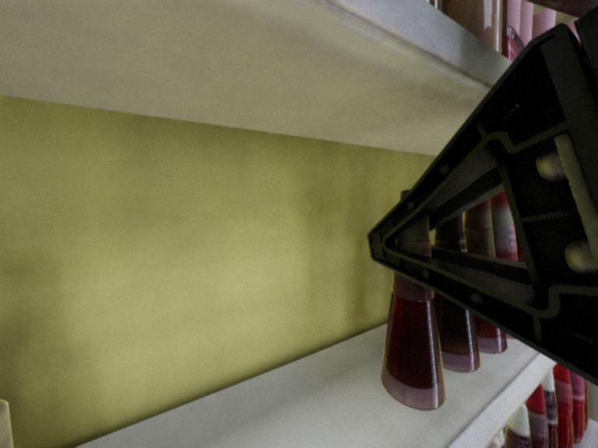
**By what amount is the surface at x=568, y=375 deeper than the surface at x=405, y=287 in meters?**
0.094 metres.

**Range to the surface at x=485, y=264 in meters?**
0.080 metres.

**Of the surface at x=471, y=228 and the surface at x=458, y=200, which sits deeper in the scene?**
The surface at x=471, y=228.

**How far is the surface at x=568, y=375 away from the surface at x=471, y=228 in meters?**
0.193 metres.

**For this image, determine the depth of the surface at x=473, y=232. Use meters.**
0.127 metres.

